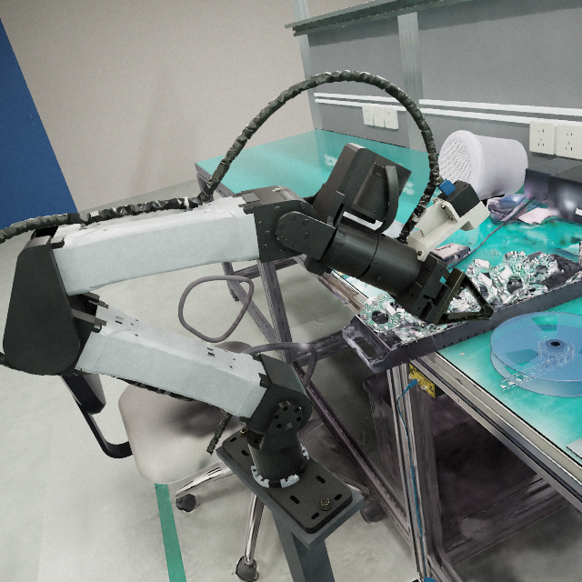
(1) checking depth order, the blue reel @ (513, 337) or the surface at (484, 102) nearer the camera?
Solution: The blue reel @ (513, 337) is closest.
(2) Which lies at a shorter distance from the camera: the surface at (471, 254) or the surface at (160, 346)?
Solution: The surface at (160, 346).
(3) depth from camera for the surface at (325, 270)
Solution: 1.8 ft or so.
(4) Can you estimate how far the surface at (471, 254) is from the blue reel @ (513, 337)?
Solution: About 1.2 ft, straight-line.
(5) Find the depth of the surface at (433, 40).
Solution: 5.6 ft or so.
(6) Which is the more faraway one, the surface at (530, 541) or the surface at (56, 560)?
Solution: The more distant is the surface at (56, 560).
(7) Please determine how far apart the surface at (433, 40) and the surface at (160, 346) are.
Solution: That's roughly 5.3 ft.
